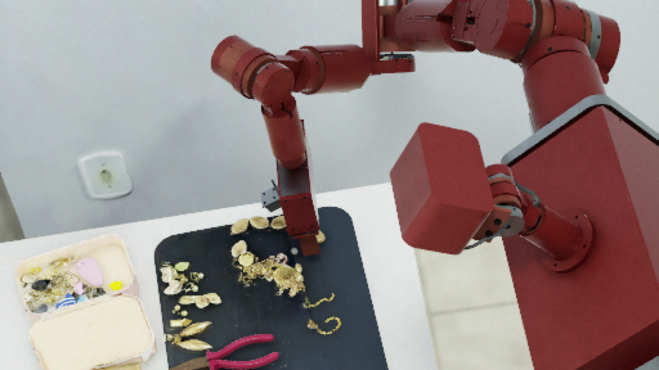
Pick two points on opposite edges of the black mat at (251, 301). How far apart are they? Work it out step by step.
Real size ≈ 29.3 cm
Edges: (161, 313), (367, 286)
Size in pixels = sqrt((367 - 161)^2 + (313 - 286)^2) = 208 px
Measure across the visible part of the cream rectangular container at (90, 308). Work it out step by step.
Real size ≈ 15.2 cm
Edges: (32, 327), (136, 294)
Size in pixels = sqrt((136 - 32)^2 + (327 - 294)^2) = 109 px
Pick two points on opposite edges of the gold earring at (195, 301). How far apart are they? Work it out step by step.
Real size ≈ 5.7 cm
Edges: (179, 303), (219, 299)
Size in pixels = sqrt((219 - 179)^2 + (303 - 299)^2) = 40 px
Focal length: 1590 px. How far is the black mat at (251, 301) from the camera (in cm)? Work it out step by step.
Depth = focal length * real size / size in pixels = 1590 * 29.3 / 208 = 224.0 cm
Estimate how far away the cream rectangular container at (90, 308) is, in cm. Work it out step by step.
Depth = focal length * real size / size in pixels = 1590 * 15.2 / 109 = 221.7 cm
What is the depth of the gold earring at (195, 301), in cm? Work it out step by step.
Depth = focal length * real size / size in pixels = 1590 * 5.7 / 40 = 226.6 cm
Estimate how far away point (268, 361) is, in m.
2.157
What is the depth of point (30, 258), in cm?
232.0
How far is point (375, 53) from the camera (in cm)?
222.2
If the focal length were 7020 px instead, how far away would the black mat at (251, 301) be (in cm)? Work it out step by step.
Depth = focal length * real size / size in pixels = 7020 * 29.3 / 208 = 988.9 cm
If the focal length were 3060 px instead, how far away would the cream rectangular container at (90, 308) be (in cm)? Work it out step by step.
Depth = focal length * real size / size in pixels = 3060 * 15.2 / 109 = 426.7 cm
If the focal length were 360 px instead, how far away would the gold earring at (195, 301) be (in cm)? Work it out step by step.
Depth = focal length * real size / size in pixels = 360 * 5.7 / 40 = 51.3 cm
